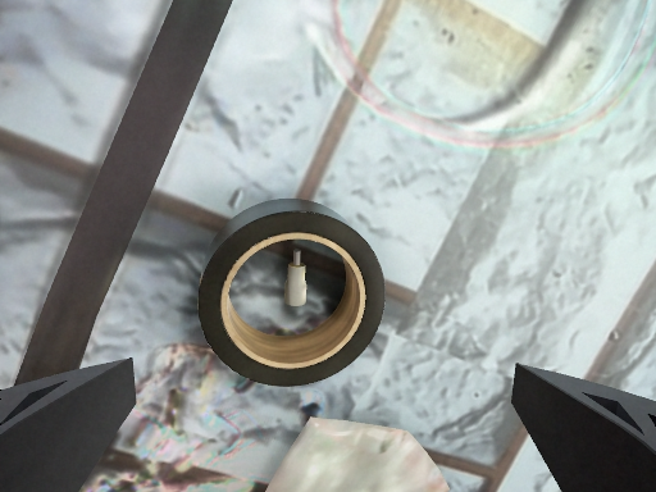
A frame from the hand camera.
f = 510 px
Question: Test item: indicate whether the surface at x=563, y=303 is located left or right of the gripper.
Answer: Relative to the gripper, the surface at x=563, y=303 is on the right.

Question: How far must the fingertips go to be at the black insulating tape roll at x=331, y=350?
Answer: The black insulating tape roll lies roughly 4.3 centimetres from the fingertips.

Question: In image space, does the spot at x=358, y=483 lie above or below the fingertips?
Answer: In the photo, the spot at x=358, y=483 is below the fingertips.

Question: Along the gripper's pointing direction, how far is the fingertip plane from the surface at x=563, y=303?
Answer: Along the gripper's pointing direction, the surface at x=563, y=303 lies ahead of the fingertips by 7.9 centimetres.

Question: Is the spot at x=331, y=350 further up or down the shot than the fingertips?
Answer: In the shot, the spot at x=331, y=350 appears further up.

